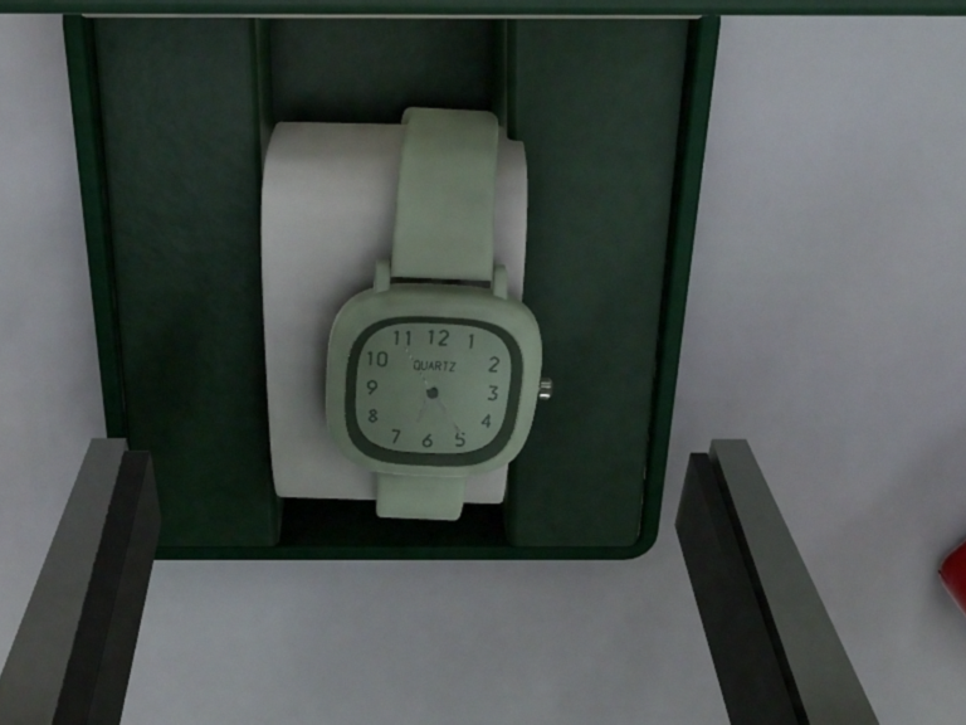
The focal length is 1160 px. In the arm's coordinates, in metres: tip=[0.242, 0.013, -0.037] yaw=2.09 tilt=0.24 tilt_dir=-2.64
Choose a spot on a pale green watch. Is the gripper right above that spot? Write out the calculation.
Pale green watch: at (472, 389)
Where the gripper would land: (407, 339)
Gap right in the image ≈ 0.011 m
Gap up in the image ≈ -0.010 m
Image right, in the arm's axes = (cos(yaw), sin(yaw)) = (cos(2.09), sin(2.09)) = (-0.496, 0.868)
Image up, in the arm's axes = (-sin(yaw), cos(yaw)) = (-0.868, -0.496)
Move = gap right × image right + gap up × image up = 0.011 × (-0.496, 0.868) + (-0.010) × (-0.868, -0.496) = (0.003, 0.015) m
Target = tip + move = (0.242, 0.013) + (0.003, 0.015) = (0.245, 0.028) m
Distance to move = √(0.003² + 0.015²) = 0.015 m
Lined up (within 0.02 m)? 0.015 < 0.02, so yes
